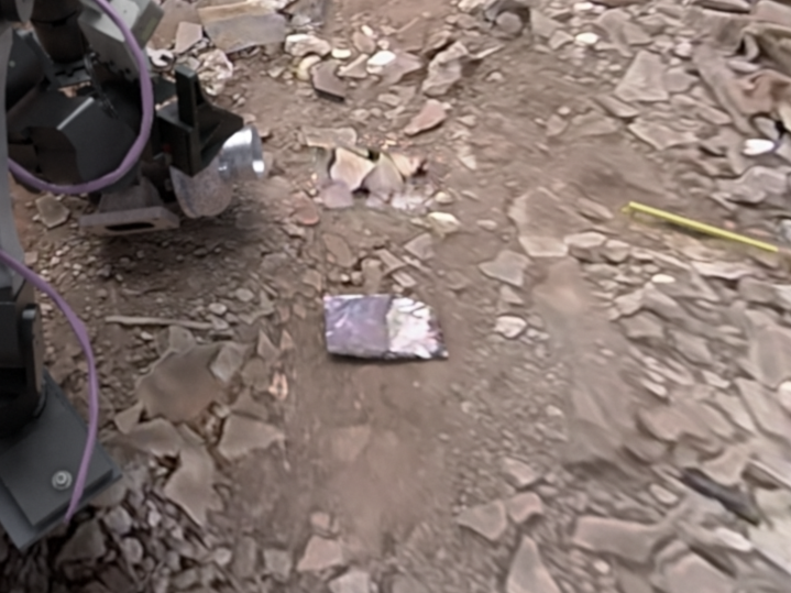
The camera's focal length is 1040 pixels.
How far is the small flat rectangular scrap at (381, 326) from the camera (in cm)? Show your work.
Actual size ~ 11.7 cm
Edges: (325, 328), (441, 324)
Size in the image = sqrt((441 - 325)**2 + (328 - 324)**2) = 116 px
Distance = focal length * actual size / size in the image = 1040 * 11.7 / 116 = 104.9 cm
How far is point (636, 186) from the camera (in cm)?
114.8
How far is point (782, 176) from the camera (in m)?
1.148
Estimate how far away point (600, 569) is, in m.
0.931
